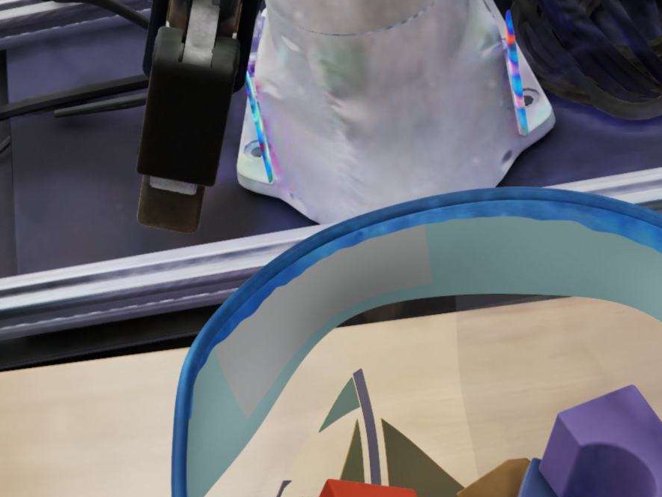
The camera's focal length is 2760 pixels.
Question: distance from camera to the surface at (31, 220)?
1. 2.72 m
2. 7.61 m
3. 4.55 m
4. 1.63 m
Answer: 4

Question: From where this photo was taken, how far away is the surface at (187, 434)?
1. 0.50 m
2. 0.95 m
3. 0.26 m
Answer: 2

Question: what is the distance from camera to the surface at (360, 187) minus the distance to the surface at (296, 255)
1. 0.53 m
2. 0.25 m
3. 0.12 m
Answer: 1

